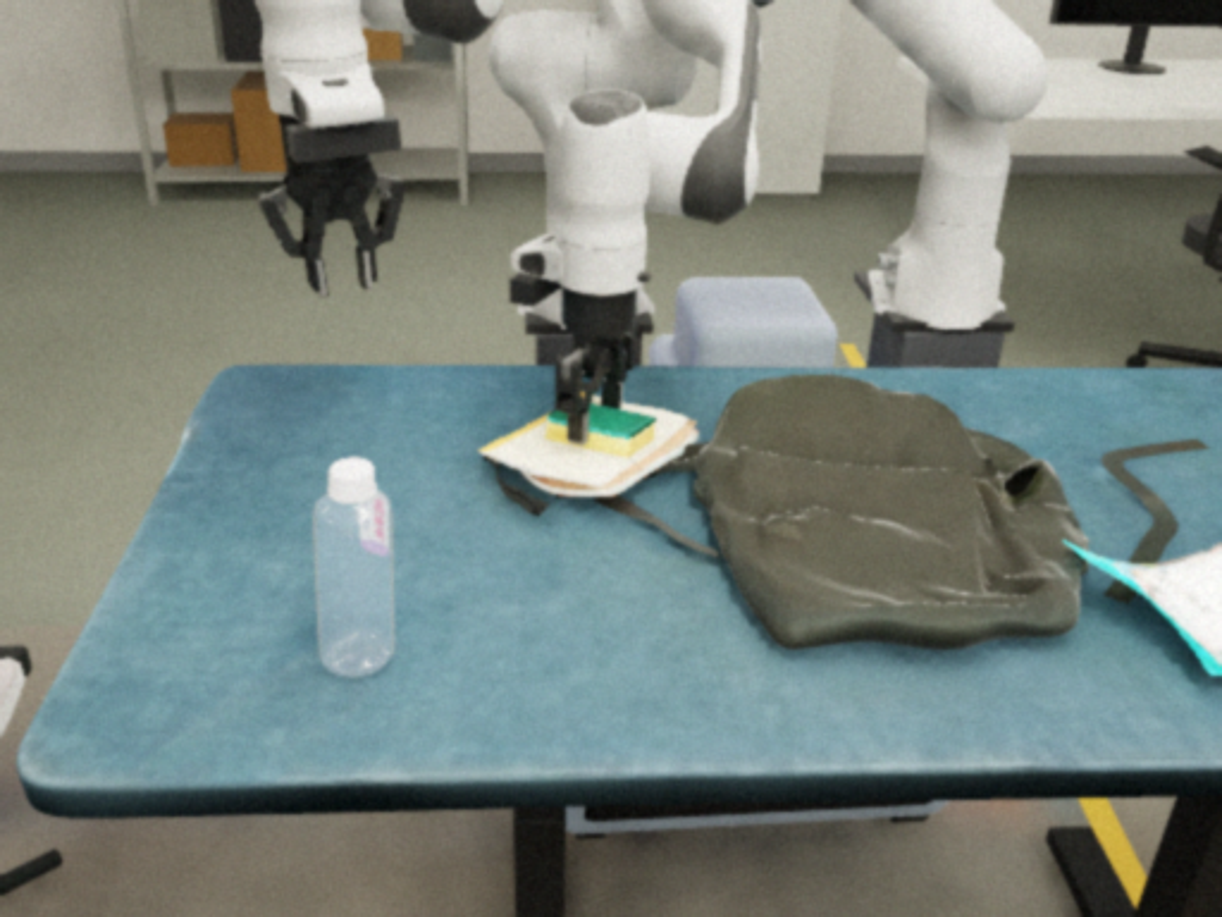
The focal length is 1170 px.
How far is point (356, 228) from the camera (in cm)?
108.3
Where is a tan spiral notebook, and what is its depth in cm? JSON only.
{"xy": [647, 466], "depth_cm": 120.3}
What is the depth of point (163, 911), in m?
1.685
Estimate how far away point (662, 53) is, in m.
1.392
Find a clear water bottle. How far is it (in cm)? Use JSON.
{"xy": [363, 602], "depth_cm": 89.9}
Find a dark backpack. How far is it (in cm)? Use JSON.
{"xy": [974, 540], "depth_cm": 109.5}
